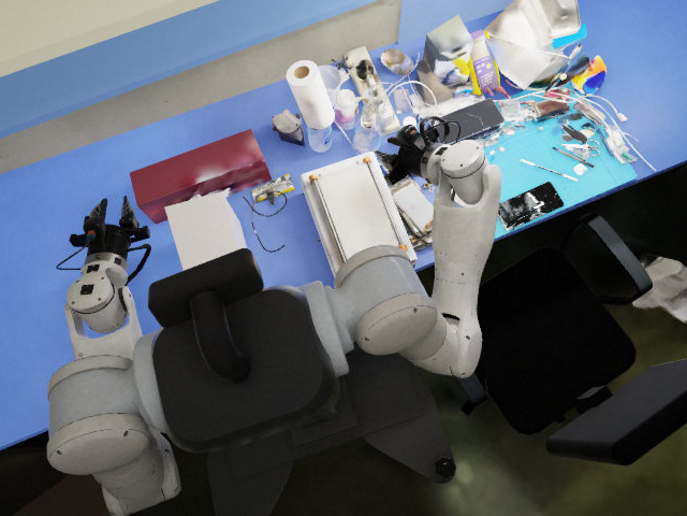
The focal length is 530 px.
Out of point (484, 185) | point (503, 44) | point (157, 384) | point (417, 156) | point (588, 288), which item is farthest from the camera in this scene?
point (588, 288)

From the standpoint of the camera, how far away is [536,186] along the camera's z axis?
4.292ft

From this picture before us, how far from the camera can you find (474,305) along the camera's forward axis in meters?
0.94

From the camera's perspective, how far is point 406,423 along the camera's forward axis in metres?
1.75

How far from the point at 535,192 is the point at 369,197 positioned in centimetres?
43.2

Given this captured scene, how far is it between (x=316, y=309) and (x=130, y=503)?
475 mm

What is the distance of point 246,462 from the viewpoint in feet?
5.68

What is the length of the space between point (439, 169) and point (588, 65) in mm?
661

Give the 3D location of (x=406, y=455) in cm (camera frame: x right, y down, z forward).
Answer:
(20.6, 64.6, 172.2)

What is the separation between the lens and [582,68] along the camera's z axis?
4.229 ft

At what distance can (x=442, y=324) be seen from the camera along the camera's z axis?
0.81 m

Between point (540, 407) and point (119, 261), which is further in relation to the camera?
point (540, 407)

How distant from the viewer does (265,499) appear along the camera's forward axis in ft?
5.57

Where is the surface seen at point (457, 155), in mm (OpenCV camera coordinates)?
(198, -177, 905)

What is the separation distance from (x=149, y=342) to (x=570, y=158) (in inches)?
43.80

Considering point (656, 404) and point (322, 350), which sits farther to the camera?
point (656, 404)

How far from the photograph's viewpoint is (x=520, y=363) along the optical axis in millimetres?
1514
